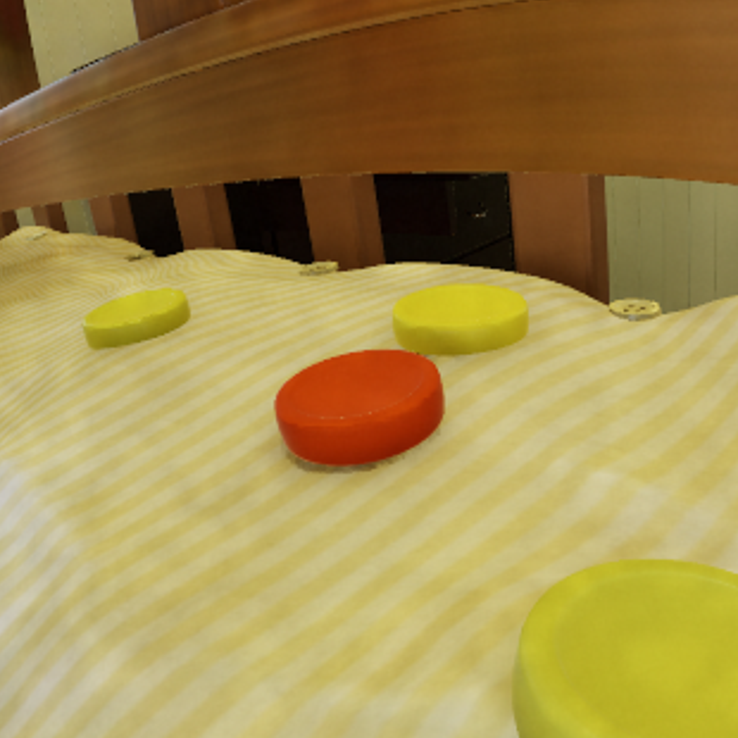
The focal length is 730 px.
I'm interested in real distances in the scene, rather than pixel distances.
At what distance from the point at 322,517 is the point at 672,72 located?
153mm

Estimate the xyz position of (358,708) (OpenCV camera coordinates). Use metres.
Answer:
(-0.001, 0.035, 0.070)

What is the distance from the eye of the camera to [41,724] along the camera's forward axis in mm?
90

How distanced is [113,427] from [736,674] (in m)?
0.13

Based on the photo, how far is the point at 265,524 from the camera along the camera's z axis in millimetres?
117

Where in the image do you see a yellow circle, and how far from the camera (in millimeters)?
(701, 677), 55 millimeters

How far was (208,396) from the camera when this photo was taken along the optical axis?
16.3 cm

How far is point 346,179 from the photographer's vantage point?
283 millimetres

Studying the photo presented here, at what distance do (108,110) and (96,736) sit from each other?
0.36 metres

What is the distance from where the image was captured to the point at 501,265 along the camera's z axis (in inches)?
70.04

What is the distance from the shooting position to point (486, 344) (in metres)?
0.16

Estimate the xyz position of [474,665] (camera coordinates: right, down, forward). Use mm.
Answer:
(10, 29, 67)

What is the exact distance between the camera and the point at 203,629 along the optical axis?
0.10m

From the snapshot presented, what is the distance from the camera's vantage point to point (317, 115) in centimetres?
27.3

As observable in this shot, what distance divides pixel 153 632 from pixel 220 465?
0.04 meters
